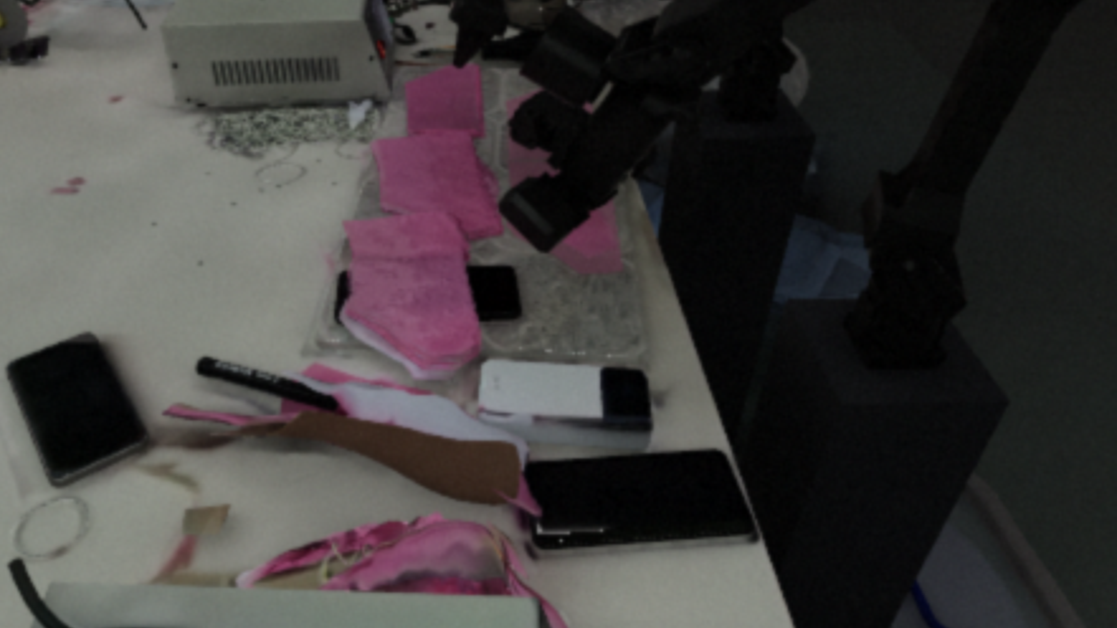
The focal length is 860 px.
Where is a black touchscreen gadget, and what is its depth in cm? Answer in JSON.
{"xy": [642, 495], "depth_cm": 63.3}
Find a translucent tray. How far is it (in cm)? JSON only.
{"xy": [558, 332], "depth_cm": 77.9}
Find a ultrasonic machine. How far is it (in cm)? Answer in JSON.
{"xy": [234, 34], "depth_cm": 110.9}
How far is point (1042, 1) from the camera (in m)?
0.560
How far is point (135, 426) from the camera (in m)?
0.698
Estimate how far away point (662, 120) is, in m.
0.689
